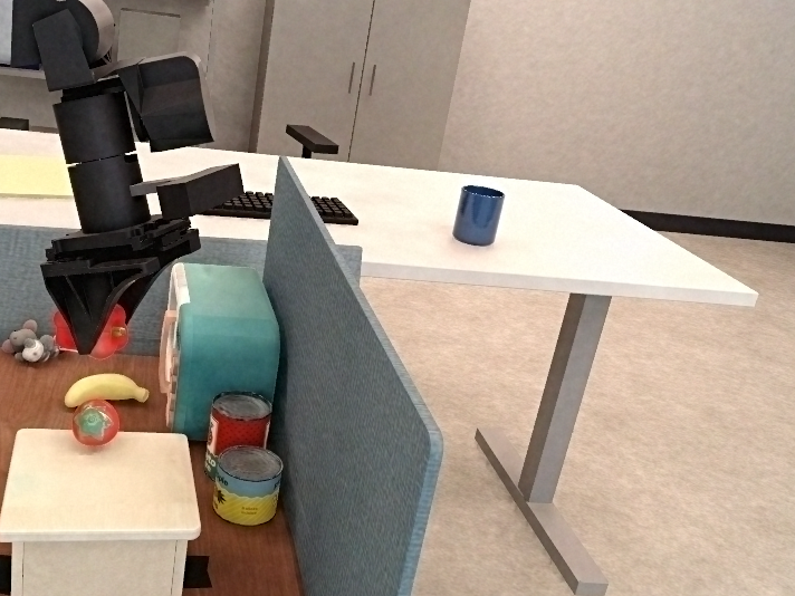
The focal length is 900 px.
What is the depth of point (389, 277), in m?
1.51
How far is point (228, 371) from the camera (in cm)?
95.6
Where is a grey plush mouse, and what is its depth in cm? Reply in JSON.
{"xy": [45, 347], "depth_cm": 113.7}
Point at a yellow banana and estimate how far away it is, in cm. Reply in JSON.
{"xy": [77, 393], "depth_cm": 103.8}
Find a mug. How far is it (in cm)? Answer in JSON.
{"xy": [476, 201], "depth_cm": 163.1}
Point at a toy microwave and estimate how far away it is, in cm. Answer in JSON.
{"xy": [208, 339], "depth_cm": 94.5}
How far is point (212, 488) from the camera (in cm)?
92.8
